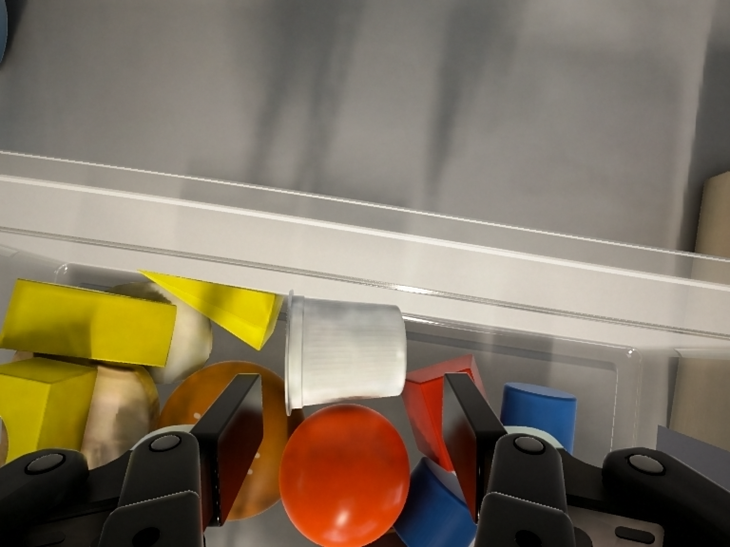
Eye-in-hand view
the yellow rectangular block at (119, 338) range from camera: 176 mm
depth offset point (337, 406) relative to point (88, 516): 90 mm
point (287, 64) behind the silvery white container at (364, 342) (depth): 59 mm
the yellow rectangular block at (119, 338)–the silvery white container at (364, 342) distance: 113 mm
the yellow wedge block at (229, 307) distance to camera: 162 mm
dist point (463, 108) to the yellow wedge block at (229, 307): 149 mm
